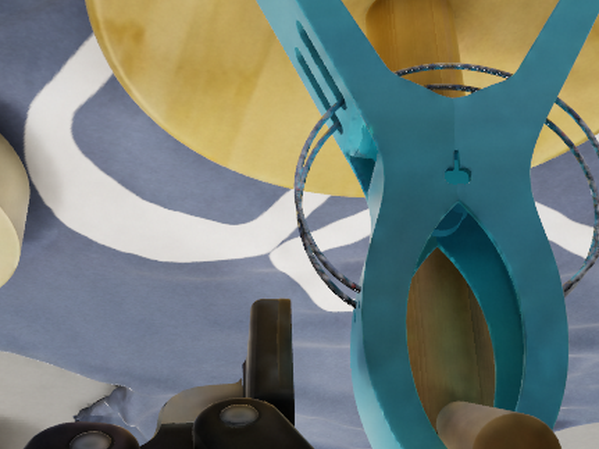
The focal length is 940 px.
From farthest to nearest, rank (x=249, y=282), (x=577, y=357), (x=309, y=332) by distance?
(x=577, y=357), (x=309, y=332), (x=249, y=282)

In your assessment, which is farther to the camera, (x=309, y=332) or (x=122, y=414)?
(x=122, y=414)

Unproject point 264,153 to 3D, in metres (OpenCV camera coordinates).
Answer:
(-0.011, -0.022, 0.290)

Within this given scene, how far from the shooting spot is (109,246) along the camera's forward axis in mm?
356

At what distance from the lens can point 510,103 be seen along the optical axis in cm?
17.0

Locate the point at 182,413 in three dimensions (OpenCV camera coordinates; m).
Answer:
(-0.016, 0.026, 0.131)

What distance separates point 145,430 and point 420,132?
362mm

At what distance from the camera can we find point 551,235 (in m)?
0.359

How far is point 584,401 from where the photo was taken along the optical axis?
19.16 inches

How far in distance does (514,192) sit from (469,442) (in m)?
0.075

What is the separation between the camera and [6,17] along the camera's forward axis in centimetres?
25.6

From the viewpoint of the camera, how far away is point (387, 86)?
0.559ft

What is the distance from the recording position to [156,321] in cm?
41.0

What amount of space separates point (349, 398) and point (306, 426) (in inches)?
1.35

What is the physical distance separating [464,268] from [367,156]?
3.0 centimetres

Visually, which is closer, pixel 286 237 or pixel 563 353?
pixel 563 353

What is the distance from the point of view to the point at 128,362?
1.433 feet
